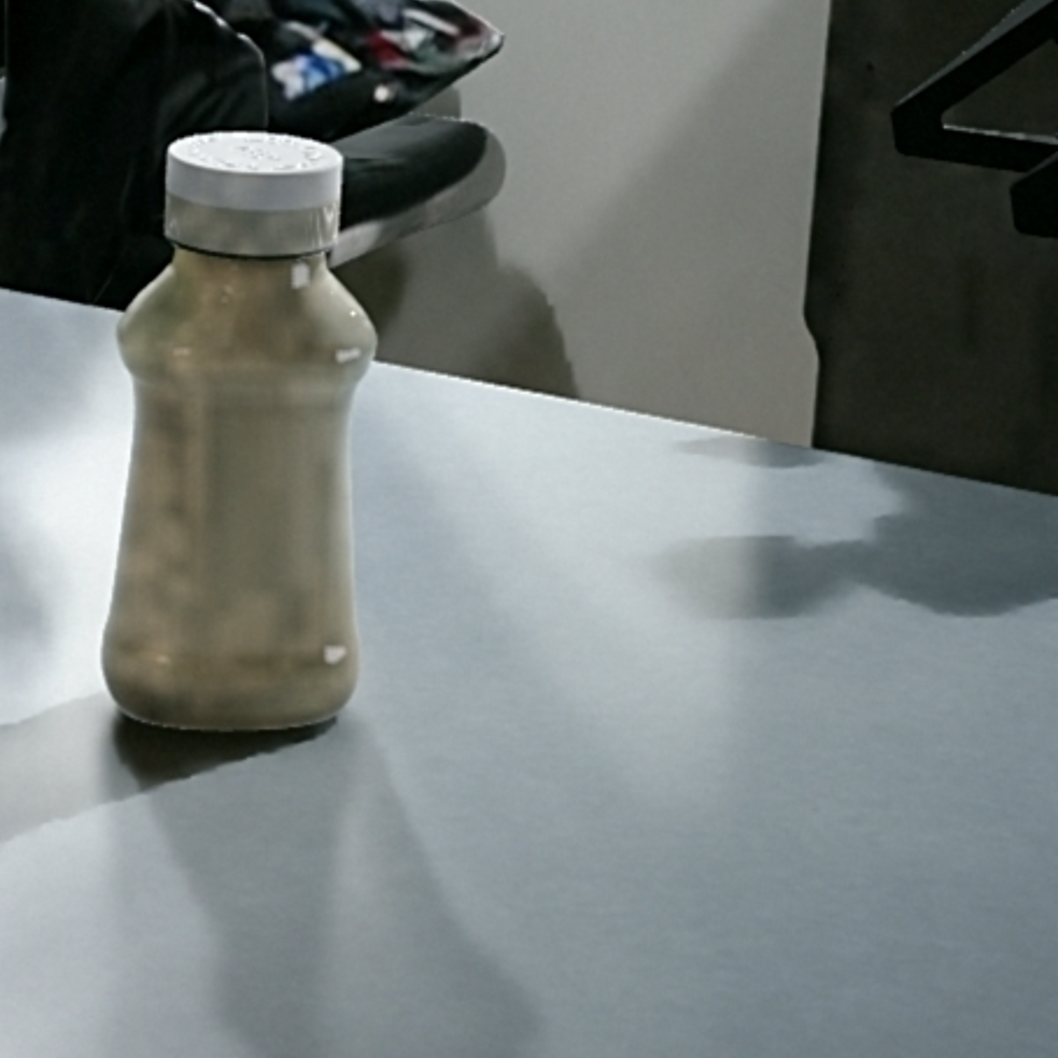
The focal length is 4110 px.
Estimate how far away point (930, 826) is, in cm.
93.4
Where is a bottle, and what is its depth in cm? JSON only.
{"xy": [262, 469], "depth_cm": 95.2}
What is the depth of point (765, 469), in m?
1.19
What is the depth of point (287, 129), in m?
2.89
